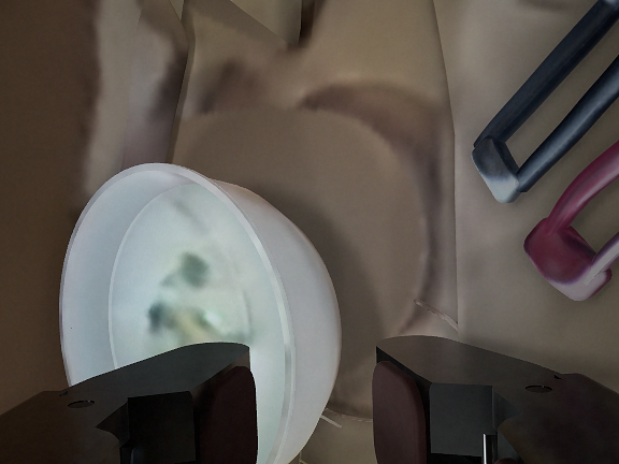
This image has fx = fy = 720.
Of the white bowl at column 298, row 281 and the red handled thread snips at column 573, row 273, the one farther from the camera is the white bowl.
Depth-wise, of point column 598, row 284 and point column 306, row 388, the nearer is point column 598, row 284.
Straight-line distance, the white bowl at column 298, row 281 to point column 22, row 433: 10.7 cm.
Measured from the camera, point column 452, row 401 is 14.9 cm away.
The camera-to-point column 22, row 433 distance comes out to 12.3 cm.
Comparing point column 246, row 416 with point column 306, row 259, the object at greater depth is point column 306, row 259.
